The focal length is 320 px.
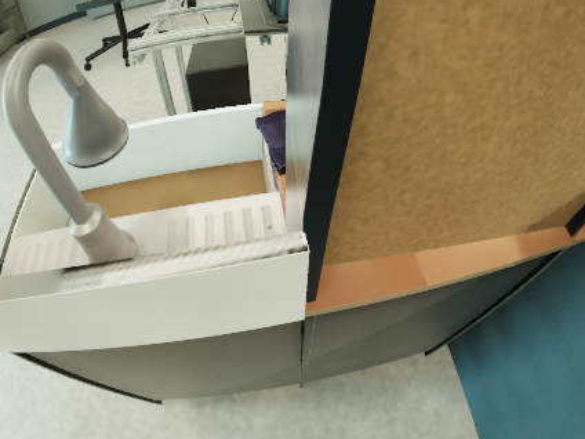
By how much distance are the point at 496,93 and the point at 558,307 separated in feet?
1.408

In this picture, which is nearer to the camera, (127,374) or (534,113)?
(534,113)

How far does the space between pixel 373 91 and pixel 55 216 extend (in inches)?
18.73

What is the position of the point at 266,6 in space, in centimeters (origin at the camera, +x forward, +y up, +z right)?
(52.2, 40.8, -5.7)

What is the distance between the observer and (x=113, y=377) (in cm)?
38.9

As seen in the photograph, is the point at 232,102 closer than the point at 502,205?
No

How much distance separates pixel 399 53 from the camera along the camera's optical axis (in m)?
0.122

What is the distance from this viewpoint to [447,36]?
11.5 centimetres

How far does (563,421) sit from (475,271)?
0.405 meters

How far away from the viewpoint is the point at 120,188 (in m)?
0.460

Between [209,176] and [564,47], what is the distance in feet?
1.485

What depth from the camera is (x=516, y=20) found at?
10.4cm

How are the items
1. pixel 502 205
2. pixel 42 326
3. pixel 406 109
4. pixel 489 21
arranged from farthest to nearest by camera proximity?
pixel 502 205, pixel 42 326, pixel 406 109, pixel 489 21

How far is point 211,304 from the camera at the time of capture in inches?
7.74

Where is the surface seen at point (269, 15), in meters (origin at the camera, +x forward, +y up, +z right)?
(0.489, 0.359, -0.047)

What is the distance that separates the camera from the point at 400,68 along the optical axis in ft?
0.422

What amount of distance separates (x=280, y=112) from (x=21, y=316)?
0.352 meters

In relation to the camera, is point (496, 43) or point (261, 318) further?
point (261, 318)

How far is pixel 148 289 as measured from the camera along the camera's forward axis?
0.545 ft

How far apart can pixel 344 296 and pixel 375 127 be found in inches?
5.85

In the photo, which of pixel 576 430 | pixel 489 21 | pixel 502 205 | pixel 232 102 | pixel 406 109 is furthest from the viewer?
pixel 232 102

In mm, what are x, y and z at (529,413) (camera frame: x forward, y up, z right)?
(410, -372, 440)

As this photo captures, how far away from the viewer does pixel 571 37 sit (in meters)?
0.107
